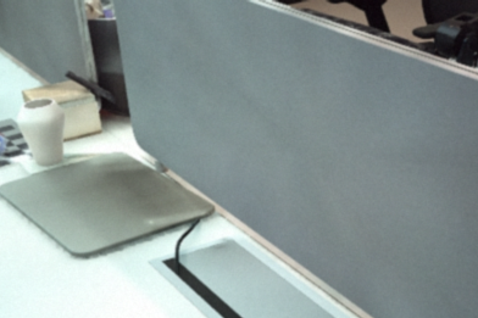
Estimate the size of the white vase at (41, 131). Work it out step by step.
Physical size: about 11.4 cm
Edge pixels: (41, 98), (41, 166)
Size in pixels = 166 - 98 = 68 px
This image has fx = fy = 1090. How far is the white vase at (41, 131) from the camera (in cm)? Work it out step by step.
Depth = focal length * physical size / size in pixels = 1090 * 11.4 / 68 = 182.7 cm
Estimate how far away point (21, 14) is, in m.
2.290
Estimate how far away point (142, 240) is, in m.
1.528
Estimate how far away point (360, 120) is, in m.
1.132
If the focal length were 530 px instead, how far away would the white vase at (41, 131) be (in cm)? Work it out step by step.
Depth = focal length * physical size / size in pixels = 530 * 11.4 / 68 = 88.9 cm
